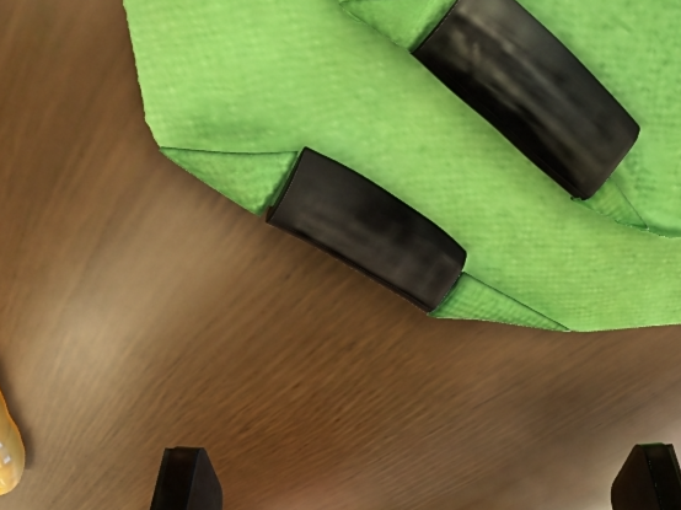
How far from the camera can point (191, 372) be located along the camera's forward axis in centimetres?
17.8

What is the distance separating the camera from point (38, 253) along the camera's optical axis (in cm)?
14.5

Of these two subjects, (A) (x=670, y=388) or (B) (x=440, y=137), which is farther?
(A) (x=670, y=388)

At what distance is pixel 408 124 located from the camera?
11.8 cm

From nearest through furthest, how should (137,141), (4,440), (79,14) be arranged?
(79,14) < (137,141) < (4,440)

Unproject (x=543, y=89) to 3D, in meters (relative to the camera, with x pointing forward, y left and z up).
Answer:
(0.104, -0.038, 0.032)

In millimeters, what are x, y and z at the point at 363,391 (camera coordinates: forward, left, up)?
(181, -7, -43)

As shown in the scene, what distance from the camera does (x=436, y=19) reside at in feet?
0.32

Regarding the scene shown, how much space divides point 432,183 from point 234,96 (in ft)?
0.15

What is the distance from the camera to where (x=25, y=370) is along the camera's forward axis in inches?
7.14

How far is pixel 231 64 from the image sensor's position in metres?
0.11

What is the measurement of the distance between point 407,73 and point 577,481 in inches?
7.70

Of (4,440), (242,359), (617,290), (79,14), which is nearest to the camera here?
(79,14)

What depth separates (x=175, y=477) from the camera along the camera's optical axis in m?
0.10

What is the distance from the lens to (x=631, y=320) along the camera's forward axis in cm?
15.1

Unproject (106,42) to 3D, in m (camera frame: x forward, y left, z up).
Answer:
(0.107, 0.047, 0.043)

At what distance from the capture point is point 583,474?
8.71 inches

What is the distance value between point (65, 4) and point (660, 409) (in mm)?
219

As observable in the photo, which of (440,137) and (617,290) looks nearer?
(440,137)

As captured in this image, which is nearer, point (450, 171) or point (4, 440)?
point (450, 171)

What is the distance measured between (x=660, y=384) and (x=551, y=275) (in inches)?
3.05

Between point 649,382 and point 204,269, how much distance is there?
0.15m
